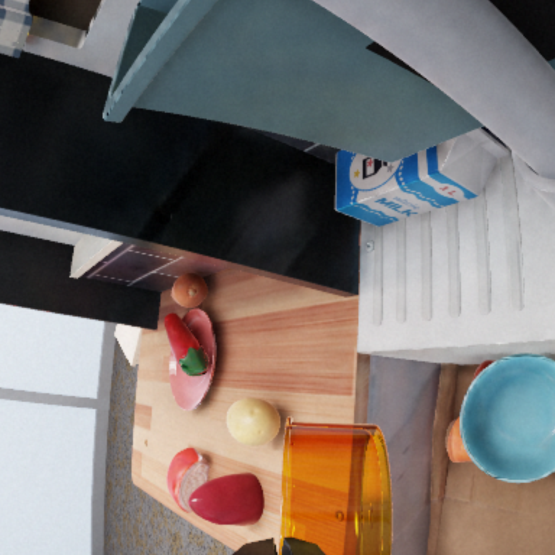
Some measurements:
For the yellow potato, the width is 3.8 cm.
Measured from the camera, the yellow potato is 31.2 cm away.
In this photo, of the blue bowl and the tap spout, the more distant one is the blue bowl.
